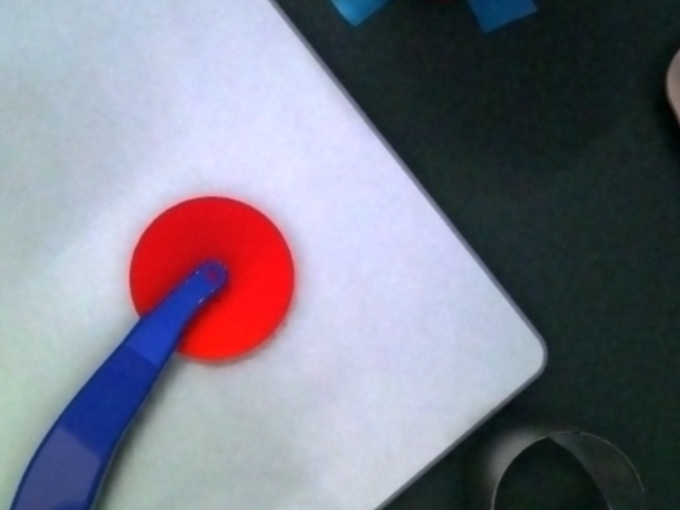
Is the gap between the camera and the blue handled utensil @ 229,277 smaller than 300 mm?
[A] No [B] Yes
[B] Yes
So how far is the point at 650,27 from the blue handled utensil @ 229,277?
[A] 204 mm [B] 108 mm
[A] 204 mm
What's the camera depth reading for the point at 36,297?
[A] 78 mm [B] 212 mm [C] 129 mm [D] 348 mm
[B] 212 mm
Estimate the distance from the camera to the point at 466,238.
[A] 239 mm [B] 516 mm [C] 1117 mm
[A] 239 mm
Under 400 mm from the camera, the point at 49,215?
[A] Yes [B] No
[A] Yes
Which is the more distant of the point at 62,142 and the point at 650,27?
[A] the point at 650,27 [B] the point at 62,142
[A] the point at 650,27
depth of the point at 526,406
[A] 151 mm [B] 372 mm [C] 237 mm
[C] 237 mm
